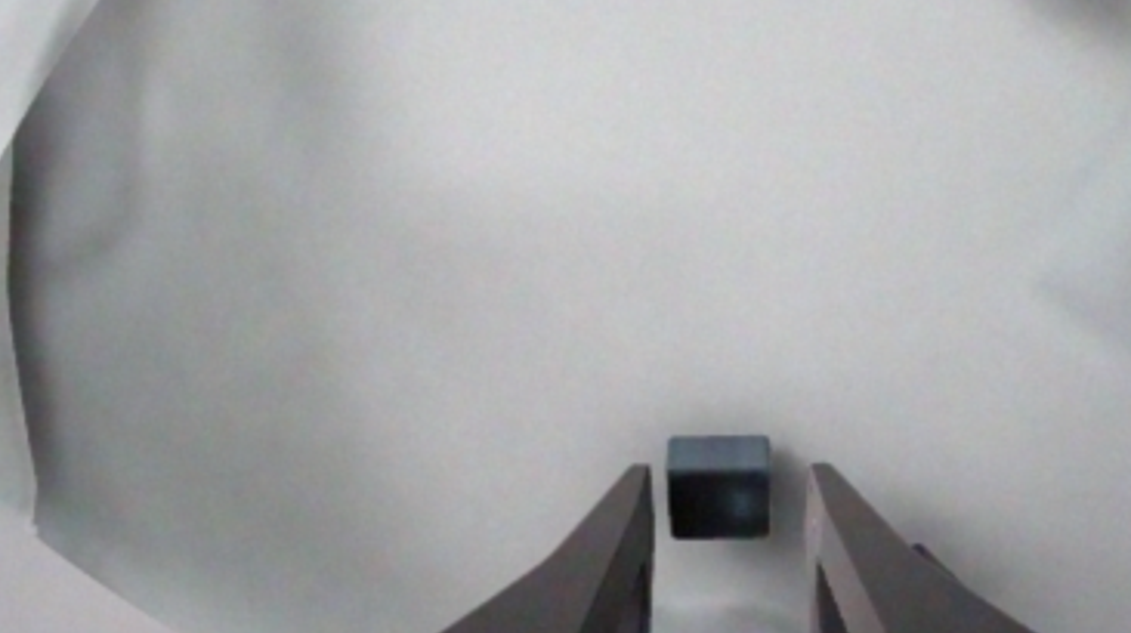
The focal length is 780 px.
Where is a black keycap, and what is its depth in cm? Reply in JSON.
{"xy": [706, 504], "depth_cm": 11.3}
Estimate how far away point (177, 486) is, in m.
0.131
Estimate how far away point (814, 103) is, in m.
0.098
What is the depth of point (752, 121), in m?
0.100
